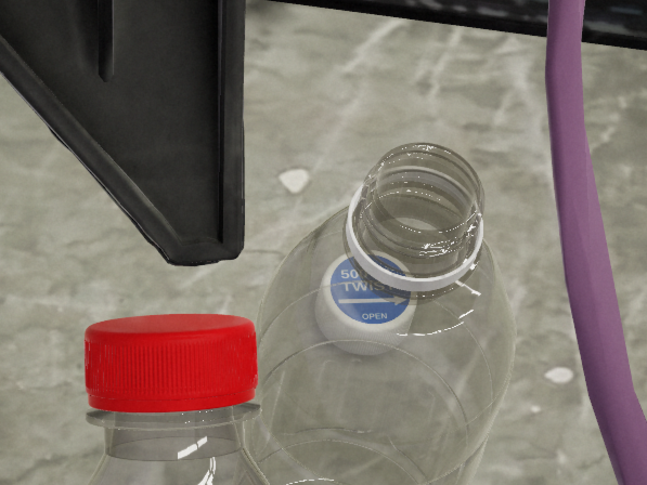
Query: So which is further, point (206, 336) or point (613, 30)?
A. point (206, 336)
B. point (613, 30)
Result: B. point (613, 30)
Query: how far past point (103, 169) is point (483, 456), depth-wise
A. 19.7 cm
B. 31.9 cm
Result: B. 31.9 cm
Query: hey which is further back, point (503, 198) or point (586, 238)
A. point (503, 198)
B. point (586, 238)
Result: A. point (503, 198)
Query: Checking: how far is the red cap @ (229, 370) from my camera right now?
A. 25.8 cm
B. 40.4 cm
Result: B. 40.4 cm
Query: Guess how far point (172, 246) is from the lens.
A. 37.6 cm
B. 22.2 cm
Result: A. 37.6 cm
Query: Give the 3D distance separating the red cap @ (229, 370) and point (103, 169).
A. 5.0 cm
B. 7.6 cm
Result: A. 5.0 cm
